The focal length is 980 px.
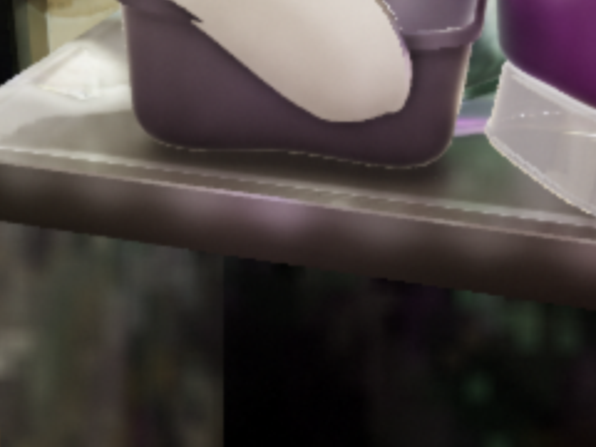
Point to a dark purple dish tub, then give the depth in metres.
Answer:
[175, 85], 0.495 metres

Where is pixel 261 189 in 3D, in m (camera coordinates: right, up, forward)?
(-0.017, 0.016, 0.457)

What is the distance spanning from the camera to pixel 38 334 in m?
0.591

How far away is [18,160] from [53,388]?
0.665ft

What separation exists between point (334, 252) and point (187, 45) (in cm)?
12.7

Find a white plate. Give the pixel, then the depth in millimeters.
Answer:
[314,11], 434 millimeters

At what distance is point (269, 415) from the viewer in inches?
42.55

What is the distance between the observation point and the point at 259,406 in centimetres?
107.8

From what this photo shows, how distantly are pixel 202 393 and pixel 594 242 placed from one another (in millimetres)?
633

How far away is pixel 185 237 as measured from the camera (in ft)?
1.543

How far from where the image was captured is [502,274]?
441 millimetres

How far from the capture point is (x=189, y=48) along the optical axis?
1.586ft

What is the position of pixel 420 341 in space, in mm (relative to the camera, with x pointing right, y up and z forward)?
(123, -119, 994)

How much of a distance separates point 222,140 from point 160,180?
57 mm

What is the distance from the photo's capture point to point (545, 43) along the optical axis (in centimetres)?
47.6

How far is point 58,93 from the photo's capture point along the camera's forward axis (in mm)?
583
